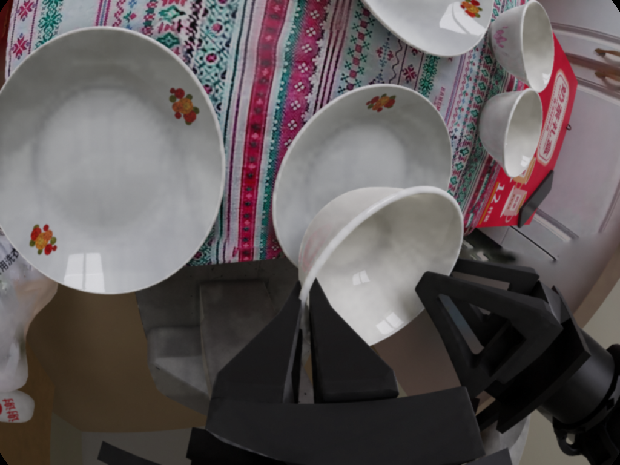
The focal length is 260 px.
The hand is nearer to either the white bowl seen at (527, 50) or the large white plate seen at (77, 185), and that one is the large white plate.
